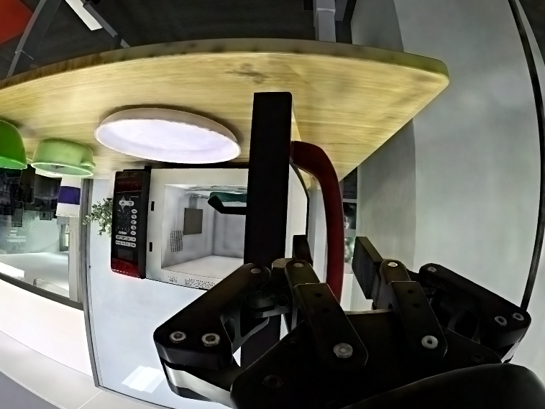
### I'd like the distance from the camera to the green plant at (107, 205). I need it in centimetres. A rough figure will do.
Roughly 75 cm.

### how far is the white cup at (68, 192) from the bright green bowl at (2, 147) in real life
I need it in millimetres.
It's about 511 mm.

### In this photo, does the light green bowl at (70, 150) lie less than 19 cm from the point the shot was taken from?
Nope

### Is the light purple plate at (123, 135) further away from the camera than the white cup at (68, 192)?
Nope

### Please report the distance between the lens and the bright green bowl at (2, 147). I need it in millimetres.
Looks like 311 mm.

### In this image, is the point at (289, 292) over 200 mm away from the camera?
Nope

